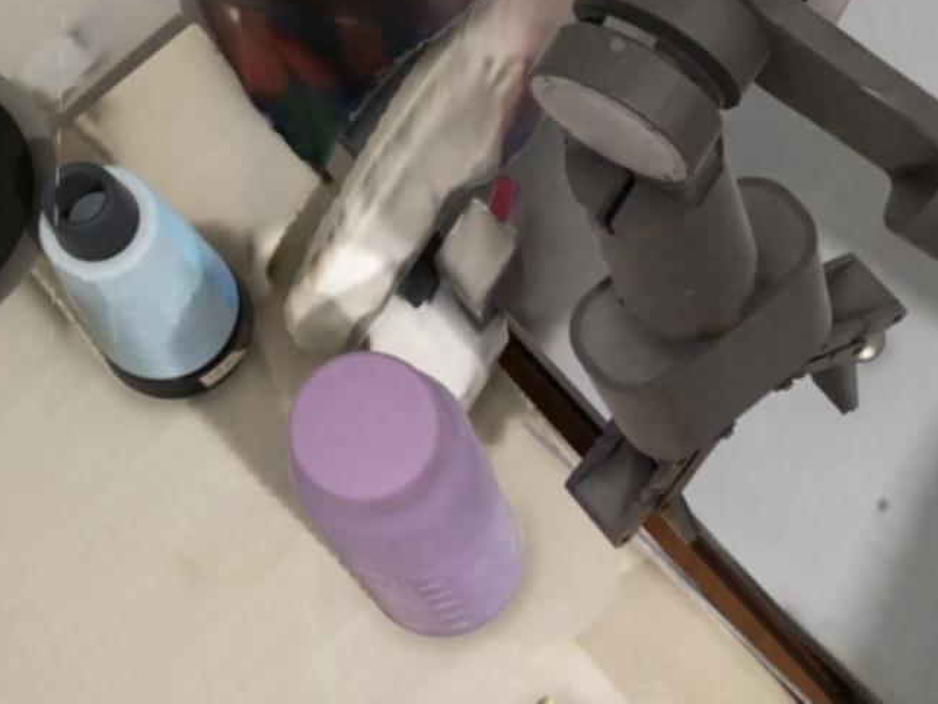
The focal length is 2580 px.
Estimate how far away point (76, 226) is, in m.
1.011
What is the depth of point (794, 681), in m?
1.871
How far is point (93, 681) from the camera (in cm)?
113.5
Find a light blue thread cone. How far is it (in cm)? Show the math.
Position in the image: (117, 279)
Endpoints: (87, 328), (190, 225)
Span in pixels = sqrt((190 - 87)^2 + (328 - 225)^2) = 146 px
True span ≈ 6.4 cm
Distance from the camera = focal length * true span / span in pixels = 2580 * 6.4 / 146 = 113.1 cm
